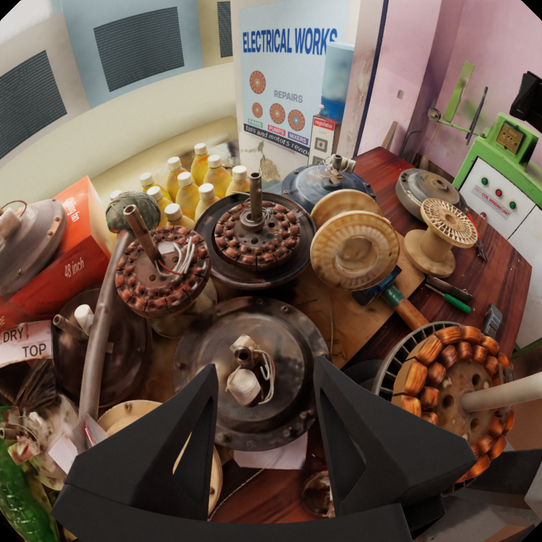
To aim directly at the grey motor cover seen at (41,226), the end effector must shift, in its own camera frame, up.
To aim directly at the spot at (30,416), the end effector must shift, in its own camera frame, down.
Aiming the tool tip at the wound stator seen at (271,226) without moving forward requires 1.4 cm right and 0.5 cm up.
Moving straight along its axis, the tool tip reaches the level of the cream plastic spool seen at (362,250) after 24.2 cm.
To be in line with the cream plastic spool seen at (362,250), the fingertips should slide 14.2 cm right.
